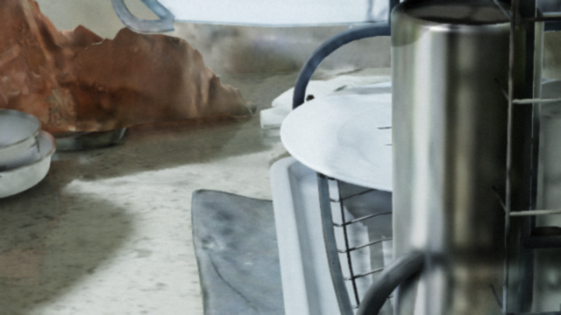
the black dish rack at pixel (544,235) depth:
68.0 cm
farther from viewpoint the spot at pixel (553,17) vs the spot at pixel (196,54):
The spot at pixel (196,54)
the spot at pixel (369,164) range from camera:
95.5 cm
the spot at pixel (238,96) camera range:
132.0 cm
